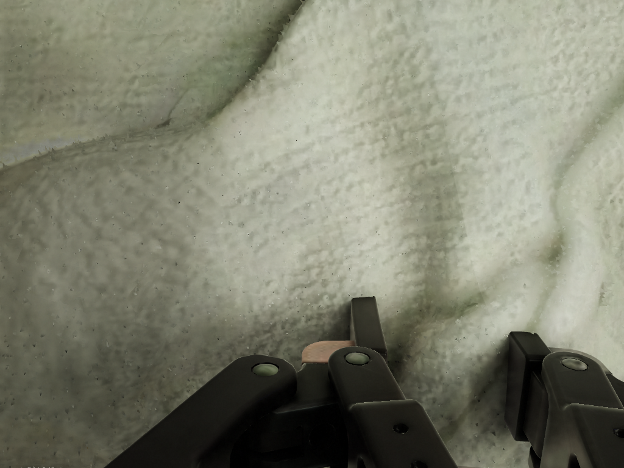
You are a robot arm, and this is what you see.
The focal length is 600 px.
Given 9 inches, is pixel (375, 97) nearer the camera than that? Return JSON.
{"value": true}

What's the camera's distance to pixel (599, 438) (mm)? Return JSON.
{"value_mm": 93}

